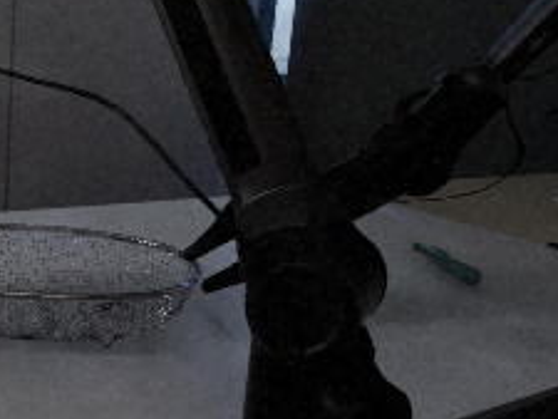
Estimate the true distance between the green peeler at column 440, row 256 and the silver wire mesh basket at column 55, row 298.
Answer: ~0.620 meters.
how far is pixel column 68, row 58 from pixel column 75, row 1 in real life
Answer: ~0.113 meters.
Let me check the distance from pixel column 58, row 402 to pixel column 18, row 26.
Answer: ~1.116 meters.
Along the viewing direction, how far away is pixel column 18, row 26?
Answer: ~1.578 meters.
Tell me how far it is between pixel column 140, row 392 and pixel column 482, row 83.
Answer: ~0.414 meters.
